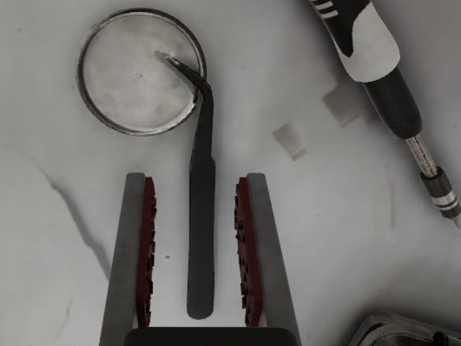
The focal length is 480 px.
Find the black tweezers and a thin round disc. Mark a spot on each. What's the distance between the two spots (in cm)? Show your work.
Black tweezers: at (200, 220), depth ≈ 16.3 cm
Thin round disc: at (114, 90), depth ≈ 14.9 cm
Offset across the image ≈ 5.1 cm
Depth offset = 16.3 - 14.9 = 1.4 cm
Straight-line distance = sqrt(offset across the image^2 + depth offset^2) = sqrt(5.1^2 + 1.4^2) = 5.3 cm
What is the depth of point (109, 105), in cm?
15.1
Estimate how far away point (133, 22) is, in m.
0.141
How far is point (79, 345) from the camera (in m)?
0.191
